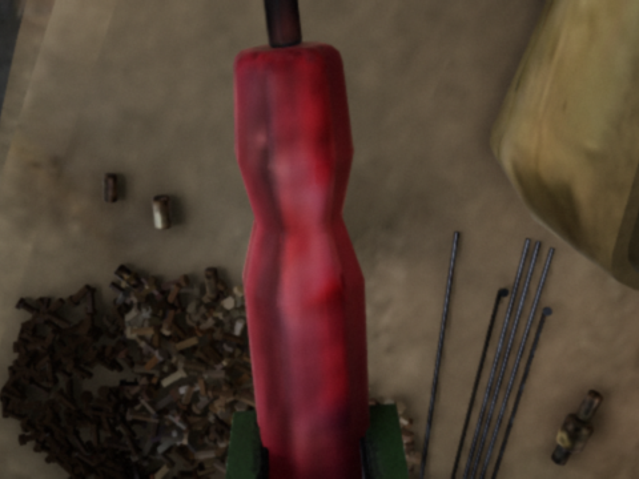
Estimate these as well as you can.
From the camera, how far is the dark spoke seen at (505,293)? Measure in mm. 304
Tell me the distance from the viewpoint to the rusty metal fitting seen at (571,427). Measure in mm. 323
Tell me the distance between the camera and the red handled screwdriver seen at (317,363). Measure in mm. 130
Camera distance of the spot at (193,409)? Measure in mm. 322
Report the depth value at the spot at (168,459). Measure in mm. 333
